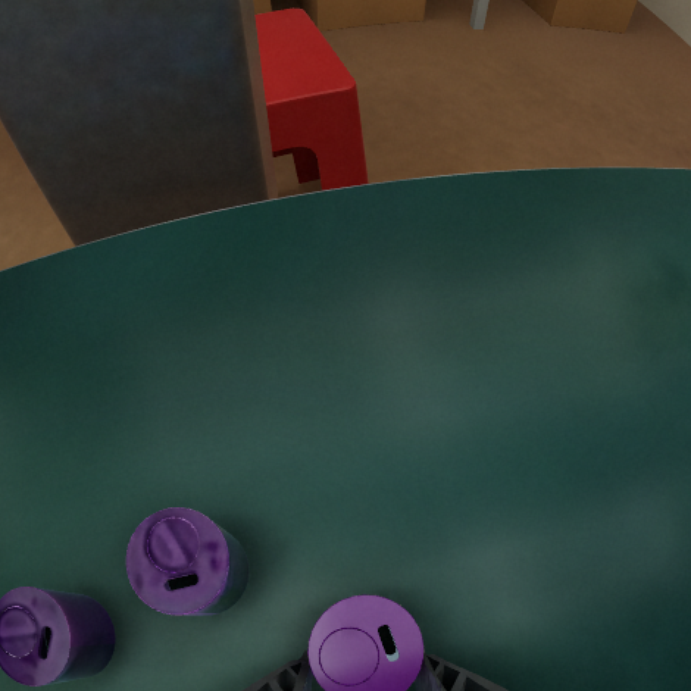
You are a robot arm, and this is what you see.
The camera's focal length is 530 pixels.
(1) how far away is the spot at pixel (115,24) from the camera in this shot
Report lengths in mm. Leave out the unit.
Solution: 166
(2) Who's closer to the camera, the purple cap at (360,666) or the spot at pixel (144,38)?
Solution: purple cap at (360,666)
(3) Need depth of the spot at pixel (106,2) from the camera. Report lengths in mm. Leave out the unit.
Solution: 157
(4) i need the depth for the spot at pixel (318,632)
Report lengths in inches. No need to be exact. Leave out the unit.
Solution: 4
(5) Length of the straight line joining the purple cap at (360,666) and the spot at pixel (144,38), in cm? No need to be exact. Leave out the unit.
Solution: 22
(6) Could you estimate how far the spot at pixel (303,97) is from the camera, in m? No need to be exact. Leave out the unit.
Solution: 0.65
